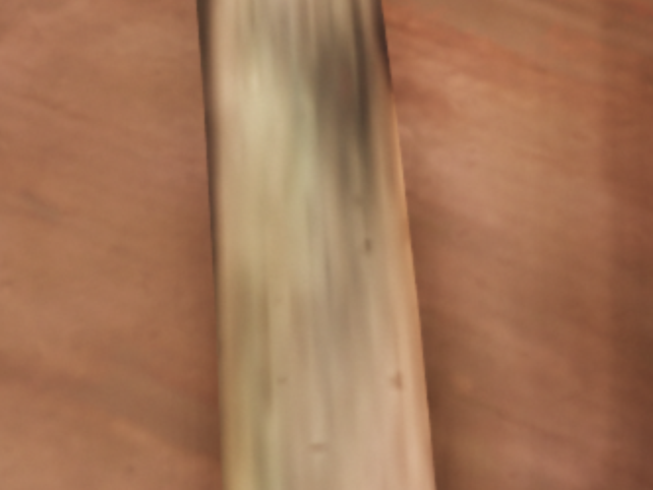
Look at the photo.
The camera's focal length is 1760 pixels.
[request] I'd like the distance from the camera to pixel (262, 250).
[reply] 16.2 cm
[request] Need depth of pixel (571, 28) from the camera.
[reply] 21.6 cm
[request] Distance of pixel (52, 461) from the lens?
[reply] 18.4 cm
[request] Which is nearer to the camera, would you say: pixel (260, 321) or pixel (99, 85)?
[reply] pixel (260, 321)
